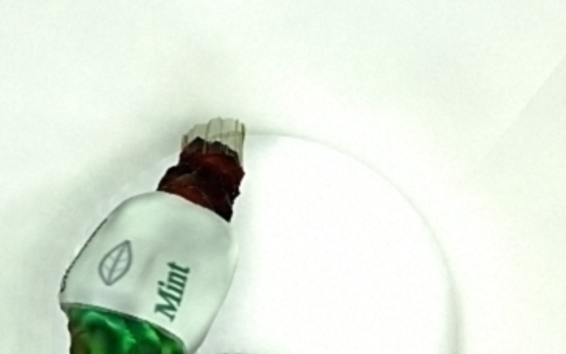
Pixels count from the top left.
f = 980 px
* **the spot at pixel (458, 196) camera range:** 0.14 m
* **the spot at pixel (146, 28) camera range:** 0.12 m
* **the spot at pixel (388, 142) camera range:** 0.14 m
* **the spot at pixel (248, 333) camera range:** 0.15 m
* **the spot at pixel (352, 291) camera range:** 0.15 m
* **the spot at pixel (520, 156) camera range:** 0.11 m
